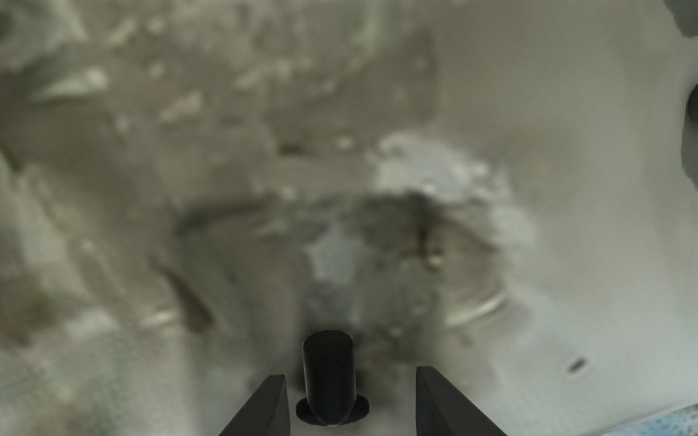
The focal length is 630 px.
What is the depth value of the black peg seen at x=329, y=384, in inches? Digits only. 4
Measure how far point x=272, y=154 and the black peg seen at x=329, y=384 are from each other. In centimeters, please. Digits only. 4
